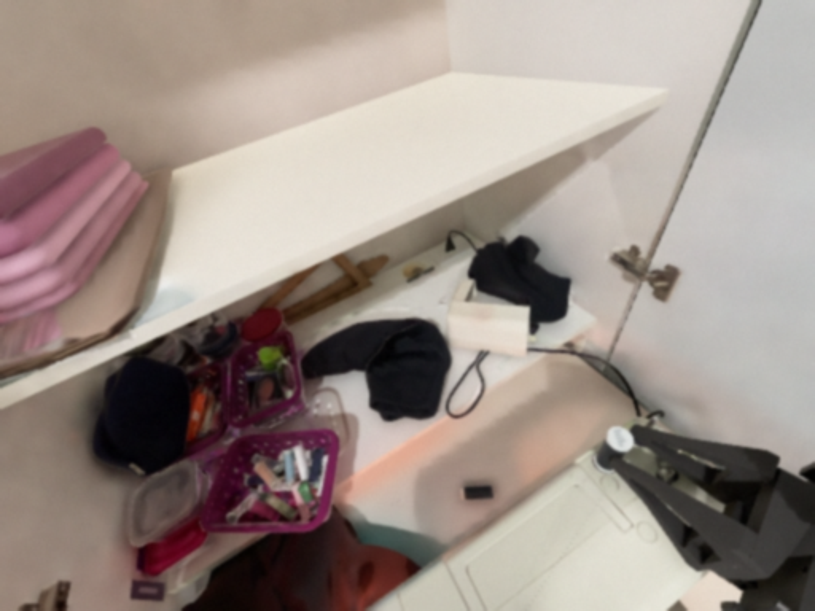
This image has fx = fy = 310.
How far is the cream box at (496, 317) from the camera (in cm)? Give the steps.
Physical span ≈ 15.9 cm
Edge pixels: (447, 310), (529, 322)
Apparent span = √((529 - 447)² + (322 - 310)²) = 83 px
Depth = focal length × physical span / apparent span = 310 × 15.9 / 83 = 59.4 cm
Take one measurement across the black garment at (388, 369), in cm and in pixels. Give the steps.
Physical span ≈ 31.6 cm
Edge pixels: (302, 374), (450, 366)
Apparent span = √((450 - 302)² + (374 - 366)²) = 148 px
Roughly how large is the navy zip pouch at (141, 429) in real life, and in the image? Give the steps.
Physical span ≈ 20.8 cm
Edge pixels: (131, 472), (158, 359)
Apparent span = √((158 - 131)² + (472 - 359)²) = 116 px
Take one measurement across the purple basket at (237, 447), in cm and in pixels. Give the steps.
Physical span ≈ 14.2 cm
Edge pixels: (269, 432), (269, 533)
Apparent span = 533 - 432 = 101 px
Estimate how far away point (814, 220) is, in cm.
30.1
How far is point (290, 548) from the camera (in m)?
0.48
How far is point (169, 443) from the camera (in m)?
0.51
